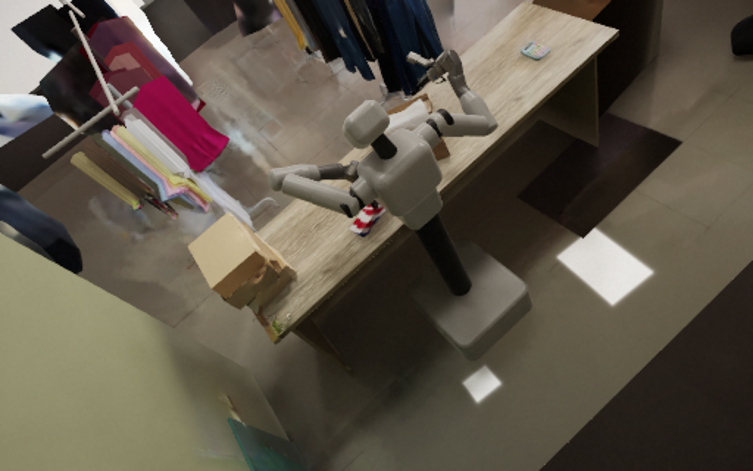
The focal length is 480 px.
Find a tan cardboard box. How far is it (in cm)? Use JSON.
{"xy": [218, 261], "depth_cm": 201.4}
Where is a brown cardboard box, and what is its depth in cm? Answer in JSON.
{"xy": [237, 302], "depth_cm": 207.1}
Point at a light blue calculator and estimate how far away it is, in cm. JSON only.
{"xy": [533, 53], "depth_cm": 240.0}
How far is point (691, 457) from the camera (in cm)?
202.2
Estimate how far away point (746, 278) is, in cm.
230.3
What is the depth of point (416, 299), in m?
2.611
